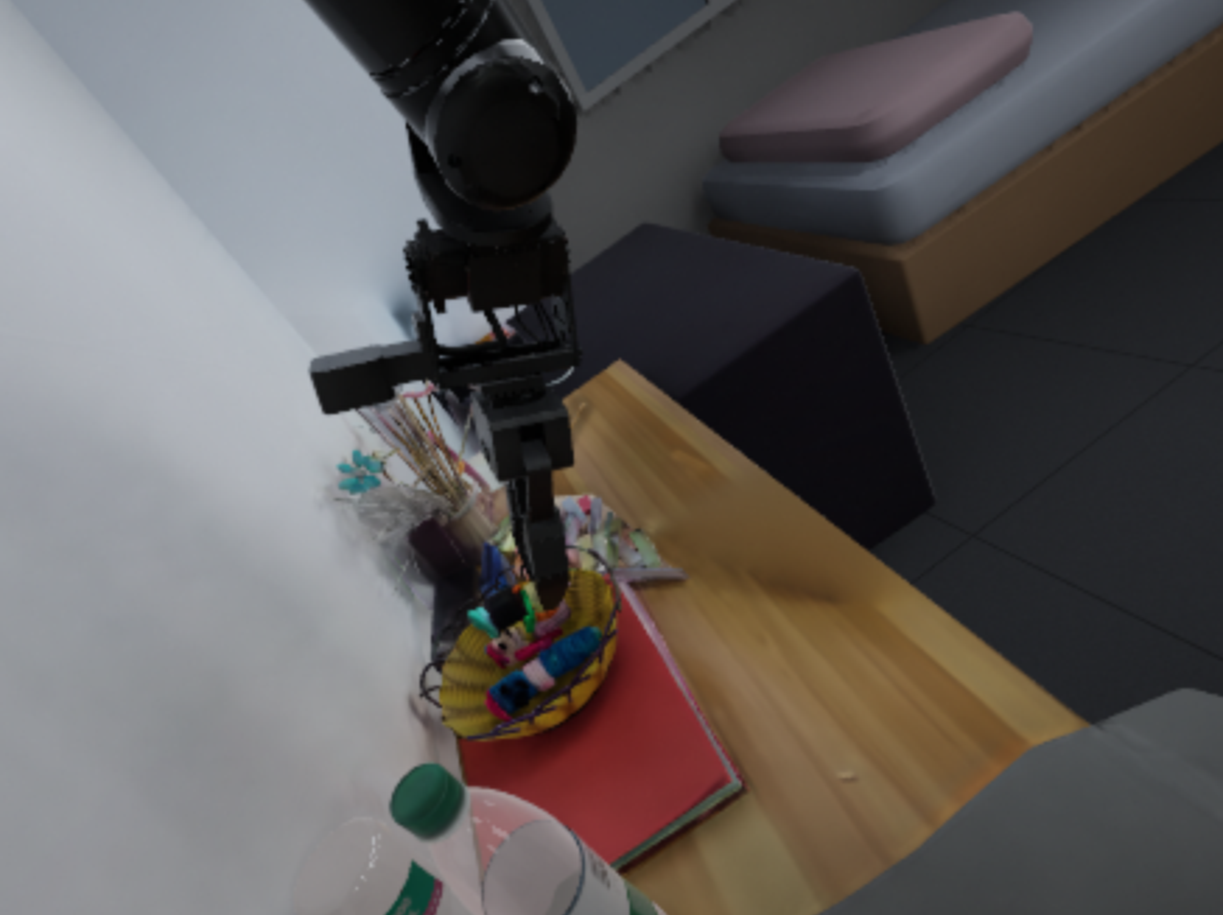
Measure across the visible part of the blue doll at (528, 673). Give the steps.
True size ≈ 11.7 cm
Edge pixels: (487, 707), (587, 626)
Apparent size = √((587 − 487)² + (707 − 626)²) = 129 px
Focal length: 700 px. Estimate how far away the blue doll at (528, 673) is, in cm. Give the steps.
Distance = focal length × true size / apparent size = 700 × 11.7 / 129 = 63.5 cm
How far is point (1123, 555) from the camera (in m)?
1.28
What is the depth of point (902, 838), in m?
0.42
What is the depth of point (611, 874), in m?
0.40
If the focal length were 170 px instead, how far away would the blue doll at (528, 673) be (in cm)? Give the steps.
Distance = focal length × true size / apparent size = 170 × 11.7 / 129 = 15.4 cm
